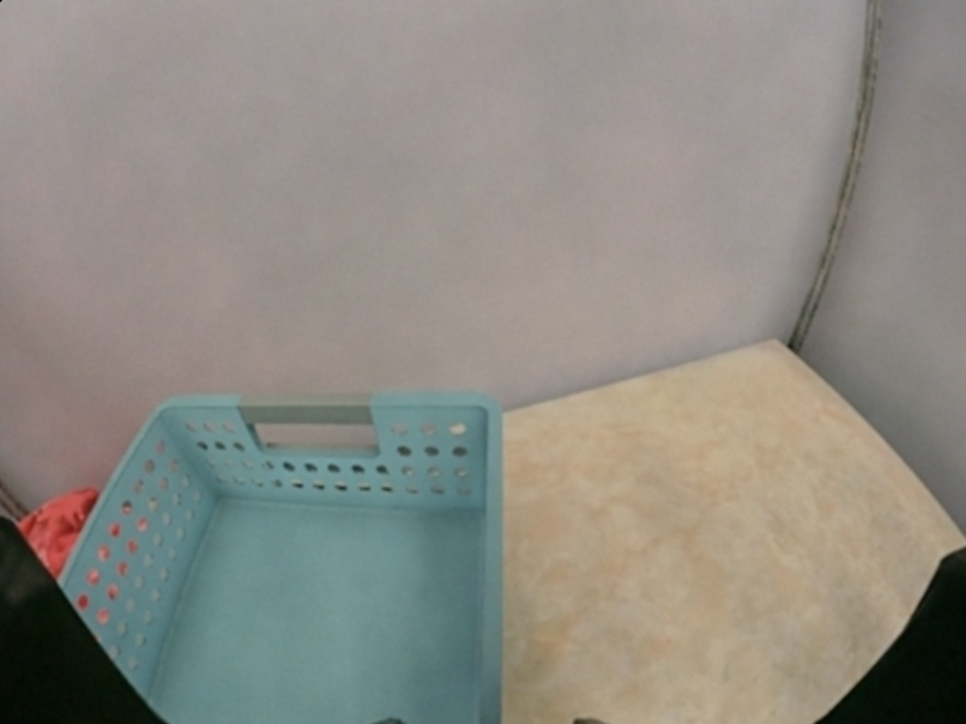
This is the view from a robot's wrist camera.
up/down in my cam frame to face the point at (162, 709) Answer: Down
up or down in the picture so the gripper points at the point at (567, 254) Answer: Up
Which one is the hand closer to, the point at (709, 603) or the blue plastic basket at (275, 577)? Answer: The blue plastic basket at (275, 577)
